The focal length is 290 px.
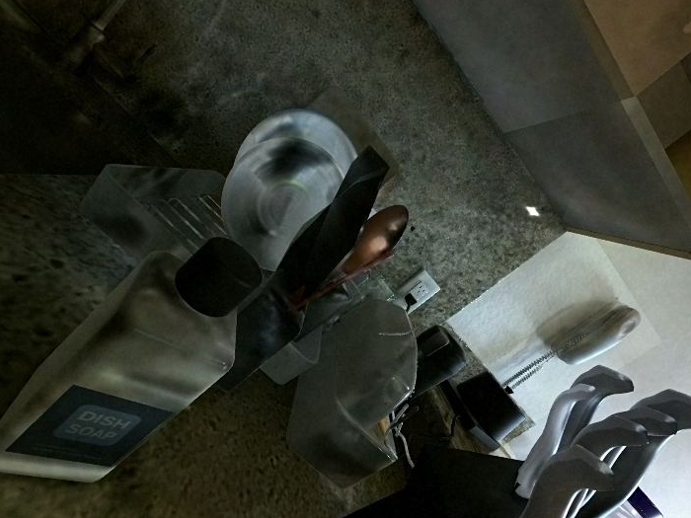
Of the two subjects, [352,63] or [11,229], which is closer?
[11,229]

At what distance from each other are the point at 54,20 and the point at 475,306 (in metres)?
1.110

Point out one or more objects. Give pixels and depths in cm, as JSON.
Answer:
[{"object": "black appliance", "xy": [484, 395], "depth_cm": 63.0}, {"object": "knife", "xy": [596, 476], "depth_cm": 12.5}, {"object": "telephone handset", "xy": [599, 341], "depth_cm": 73.0}]

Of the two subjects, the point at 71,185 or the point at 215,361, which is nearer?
the point at 215,361

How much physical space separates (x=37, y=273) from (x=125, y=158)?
1.250 ft

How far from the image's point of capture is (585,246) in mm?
730

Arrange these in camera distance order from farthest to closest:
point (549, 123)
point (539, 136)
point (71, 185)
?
1. point (539, 136)
2. point (549, 123)
3. point (71, 185)

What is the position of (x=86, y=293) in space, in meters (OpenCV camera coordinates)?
(-0.246, 0.033, 0.274)

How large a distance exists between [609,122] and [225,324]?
1.806 ft

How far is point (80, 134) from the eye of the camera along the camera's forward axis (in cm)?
53.1

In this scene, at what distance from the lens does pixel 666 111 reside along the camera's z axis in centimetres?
63.8

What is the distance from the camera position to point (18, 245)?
25.6cm

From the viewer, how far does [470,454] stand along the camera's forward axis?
0.830ft

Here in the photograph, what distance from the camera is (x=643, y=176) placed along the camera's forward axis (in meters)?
0.422

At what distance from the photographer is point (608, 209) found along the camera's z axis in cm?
53.2

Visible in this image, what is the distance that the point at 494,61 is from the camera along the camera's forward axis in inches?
20.09

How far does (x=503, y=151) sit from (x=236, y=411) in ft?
2.328

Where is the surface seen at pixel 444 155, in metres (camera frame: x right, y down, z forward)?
(0.223, -0.231, 0.650)
